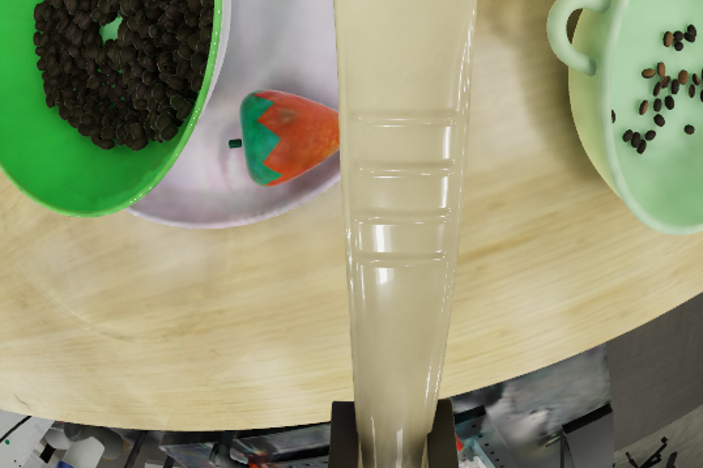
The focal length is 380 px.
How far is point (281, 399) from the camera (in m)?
0.271
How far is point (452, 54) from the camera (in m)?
0.054
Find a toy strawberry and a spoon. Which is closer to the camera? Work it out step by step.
Toy strawberry: at (286, 139), depth ~ 14.6 cm
Spoon: at (393, 170), depth ~ 5.8 cm
Compare the depths: 5.8 < 14.6
Closer: spoon
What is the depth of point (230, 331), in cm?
24.0
